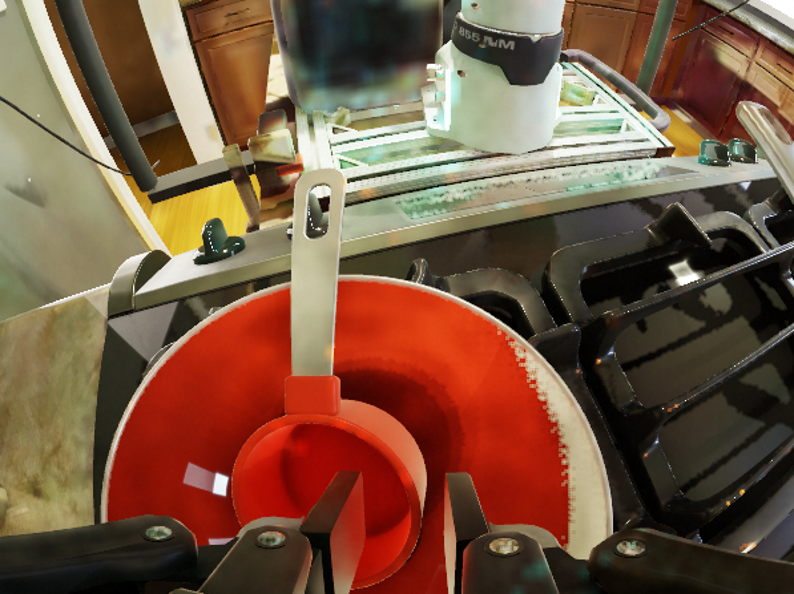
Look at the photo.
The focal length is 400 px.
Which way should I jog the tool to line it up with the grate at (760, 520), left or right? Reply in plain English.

From the hand's current position, the grate at (760, 520) is to the right.

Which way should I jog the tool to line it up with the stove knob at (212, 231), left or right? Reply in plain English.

From the hand's current position, the stove knob at (212, 231) is to the left.

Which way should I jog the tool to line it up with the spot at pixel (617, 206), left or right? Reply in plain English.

From the hand's current position, the spot at pixel (617, 206) is to the right.

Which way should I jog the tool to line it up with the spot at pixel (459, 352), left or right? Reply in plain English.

From the hand's current position, the spot at pixel (459, 352) is to the right.

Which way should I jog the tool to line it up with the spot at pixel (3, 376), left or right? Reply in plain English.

From the hand's current position, the spot at pixel (3, 376) is to the left.

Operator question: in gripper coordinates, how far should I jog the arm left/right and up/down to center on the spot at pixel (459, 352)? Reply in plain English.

The in-plane displacement from the gripper axis to the spot at pixel (459, 352) amounts to 16 millimeters right and 40 millimeters up.

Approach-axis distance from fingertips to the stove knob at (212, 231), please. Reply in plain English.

Measured along the approach axis, the fingertips are short of the stove knob at (212, 231) by 164 millimeters.

